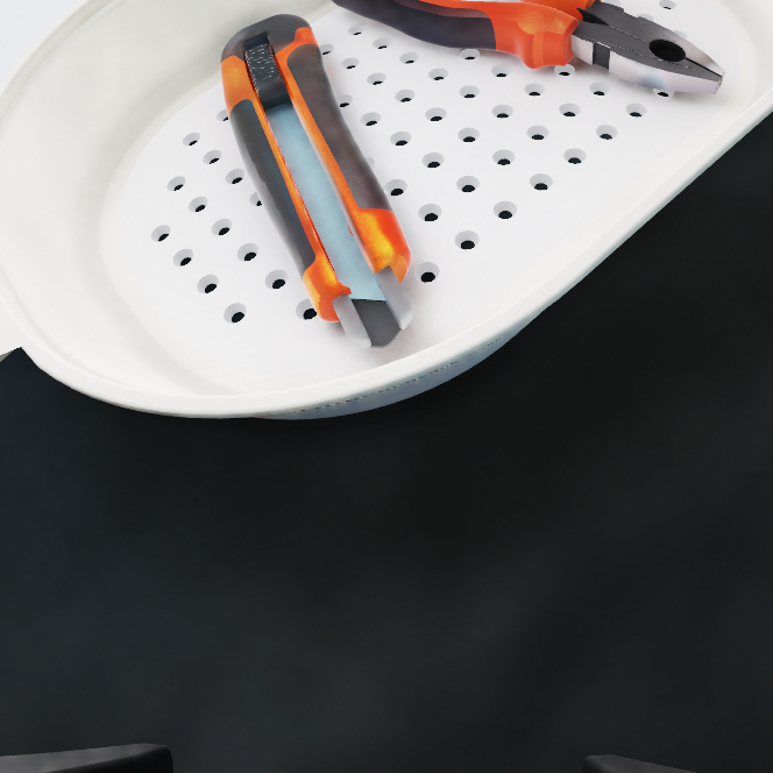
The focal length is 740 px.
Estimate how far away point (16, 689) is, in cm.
17.3
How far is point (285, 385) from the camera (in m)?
0.20
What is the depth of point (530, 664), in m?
0.16
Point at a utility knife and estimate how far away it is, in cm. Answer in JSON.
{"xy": [344, 285], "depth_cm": 19.1}
